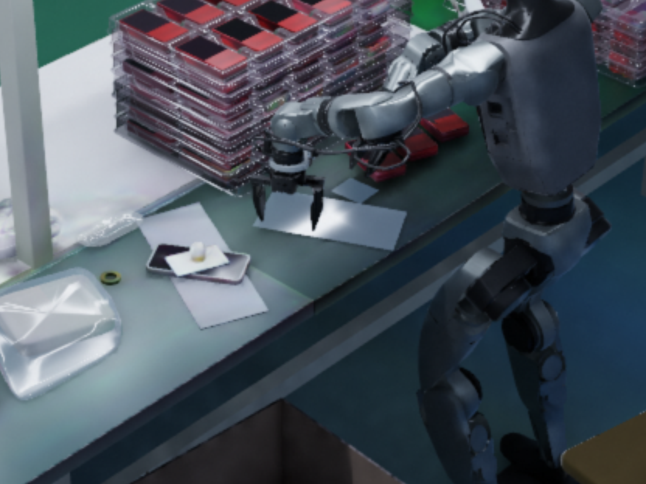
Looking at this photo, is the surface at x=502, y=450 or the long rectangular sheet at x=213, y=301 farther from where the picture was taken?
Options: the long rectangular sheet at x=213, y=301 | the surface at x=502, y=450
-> the surface at x=502, y=450
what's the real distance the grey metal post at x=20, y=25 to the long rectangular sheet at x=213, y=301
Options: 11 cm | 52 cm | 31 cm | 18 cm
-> 52 cm
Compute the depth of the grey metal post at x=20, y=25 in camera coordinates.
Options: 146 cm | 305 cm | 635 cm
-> 305 cm
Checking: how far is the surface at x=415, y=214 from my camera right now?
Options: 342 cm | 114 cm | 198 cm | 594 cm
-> 342 cm
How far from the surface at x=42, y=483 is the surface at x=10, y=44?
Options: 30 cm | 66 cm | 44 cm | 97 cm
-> 66 cm
